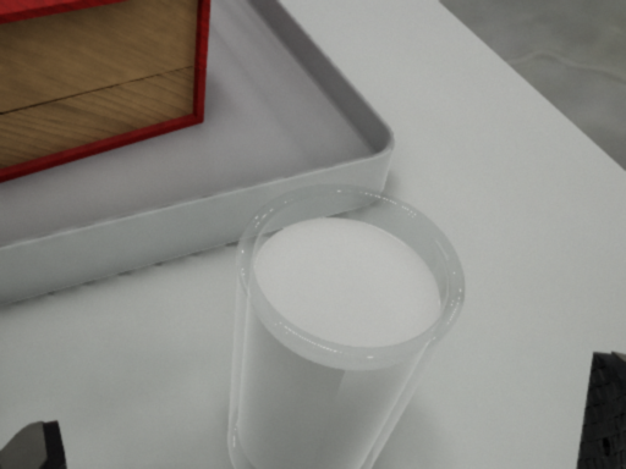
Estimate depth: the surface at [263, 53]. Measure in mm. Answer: 387 millimetres
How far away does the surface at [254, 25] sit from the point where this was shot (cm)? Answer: 40.0 centimetres
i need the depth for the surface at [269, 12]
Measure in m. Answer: 0.391 metres
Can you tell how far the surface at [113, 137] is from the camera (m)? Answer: 0.319 metres
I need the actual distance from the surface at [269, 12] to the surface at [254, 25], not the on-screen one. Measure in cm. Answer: 1.3 centimetres
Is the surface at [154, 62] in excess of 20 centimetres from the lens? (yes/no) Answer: yes
